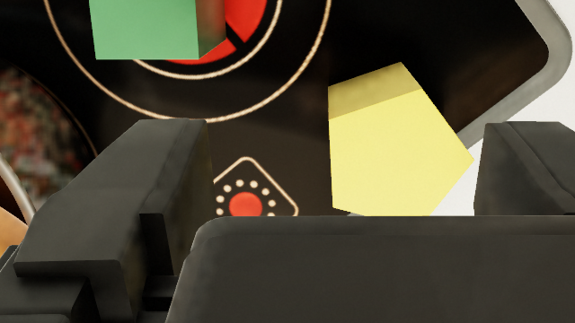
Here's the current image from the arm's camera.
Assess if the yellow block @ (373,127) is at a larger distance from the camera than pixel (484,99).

no

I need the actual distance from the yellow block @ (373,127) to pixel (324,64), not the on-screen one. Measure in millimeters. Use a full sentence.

Pixel (324,64) lies at a distance from the yellow block @ (373,127) of about 43 mm.

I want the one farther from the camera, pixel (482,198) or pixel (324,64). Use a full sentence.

Seen from the camera, of pixel (482,198) and pixel (324,64) the further one is pixel (324,64).

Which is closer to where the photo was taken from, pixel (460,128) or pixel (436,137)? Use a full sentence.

Comparing pixel (460,128) with pixel (436,137), the nearer to the camera is pixel (436,137).

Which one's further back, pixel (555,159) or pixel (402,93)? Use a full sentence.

Between pixel (555,159) and pixel (402,93), the object deeper in the scene is pixel (402,93).

